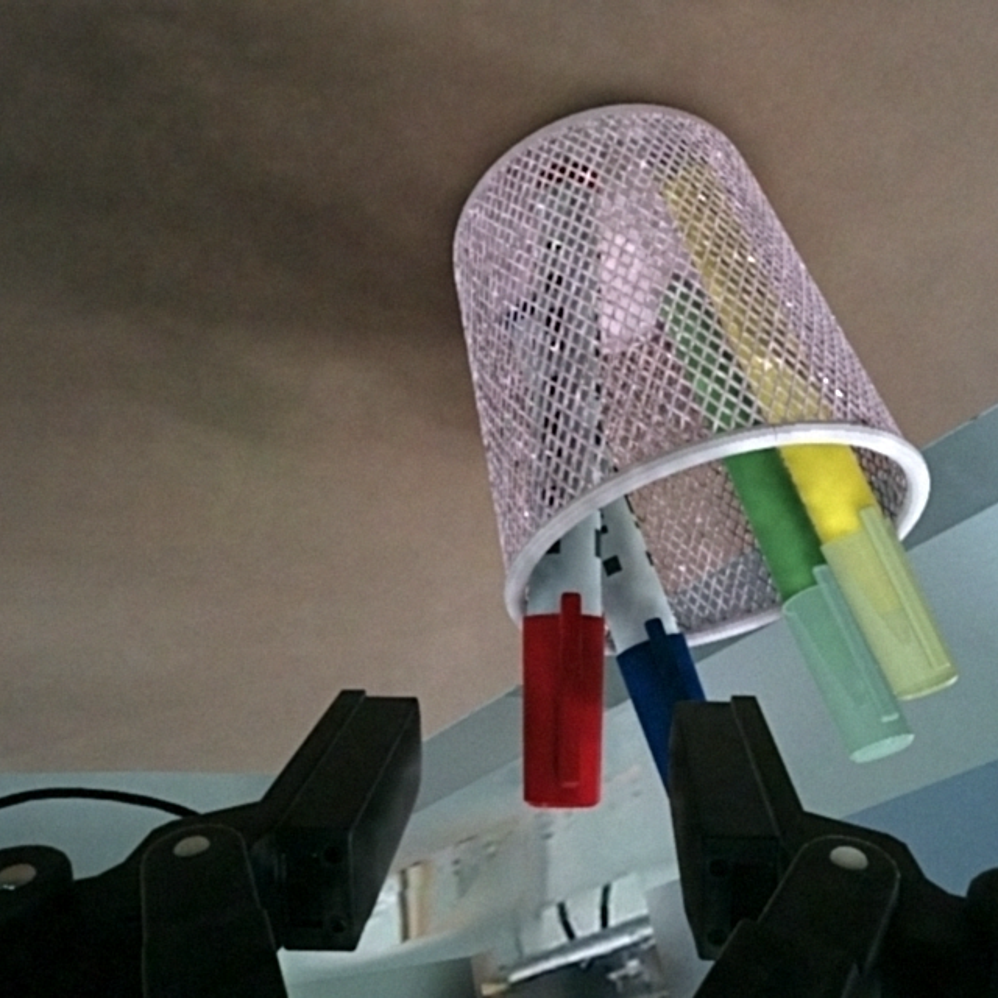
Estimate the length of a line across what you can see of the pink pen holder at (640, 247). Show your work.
Physical size: about 12.5 cm
Edge pixels: (493, 165), (768, 623)
Apparent size = sqrt((768 - 493)^2 + (623 - 165)^2) = 534 px
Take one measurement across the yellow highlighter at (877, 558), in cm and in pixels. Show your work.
Physical size: about 1.5 cm
Edge pixels: (835, 579), (902, 546)
Apparent size = sqrt((902 - 835)^2 + (579 - 546)^2) = 75 px
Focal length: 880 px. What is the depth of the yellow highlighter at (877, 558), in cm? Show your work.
Depth = focal length * physical size / apparent size = 880 * 1.5 / 75 = 17.6 cm
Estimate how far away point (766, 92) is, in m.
0.204
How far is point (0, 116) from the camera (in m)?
0.169
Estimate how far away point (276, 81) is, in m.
0.176
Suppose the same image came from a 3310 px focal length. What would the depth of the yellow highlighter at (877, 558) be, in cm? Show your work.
Depth = focal length * physical size / apparent size = 3310 * 1.5 / 75 = 66.2 cm
